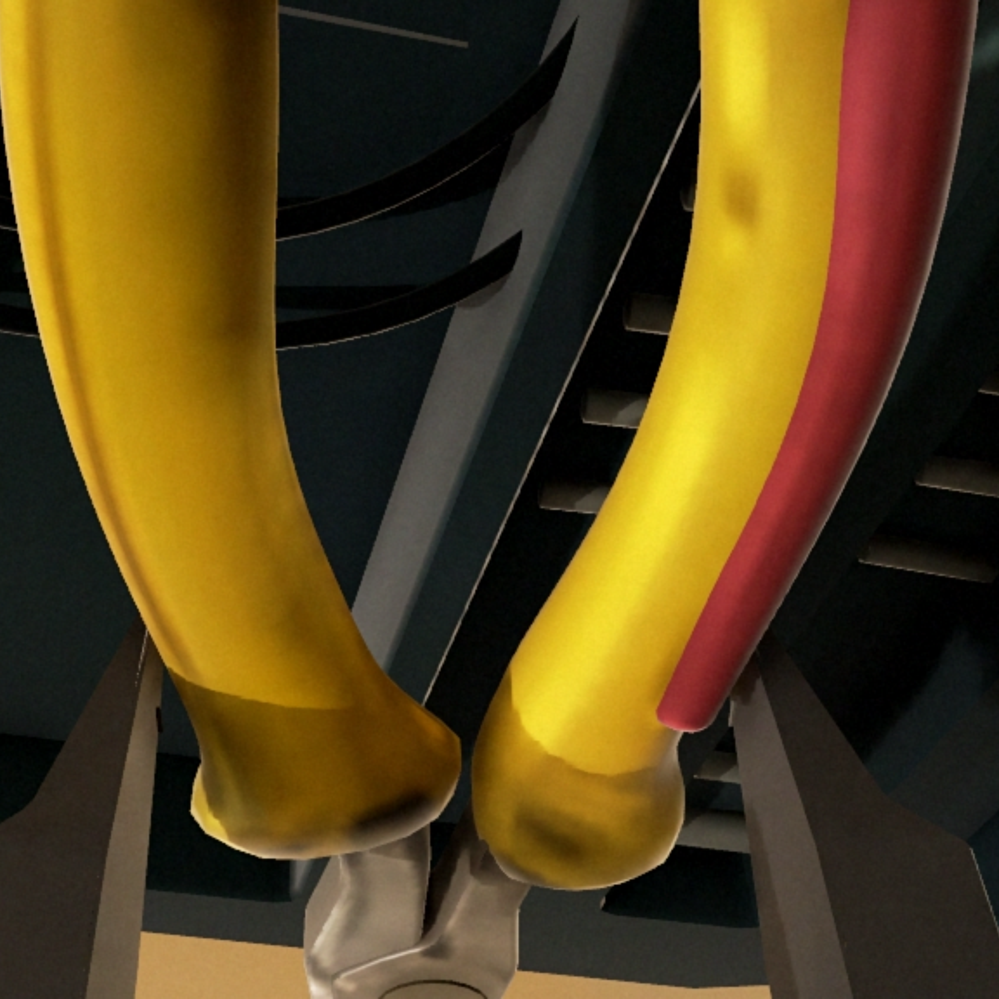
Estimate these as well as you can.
What lateral correction lines the TCP up with the thin black strips at (547, 71)?
-> right 14 millimetres
What is the forward (approach-axis) distance from the jaw tips to the thin black strips at (547, 71)?
A. 58 millimetres B. 121 millimetres
-> A
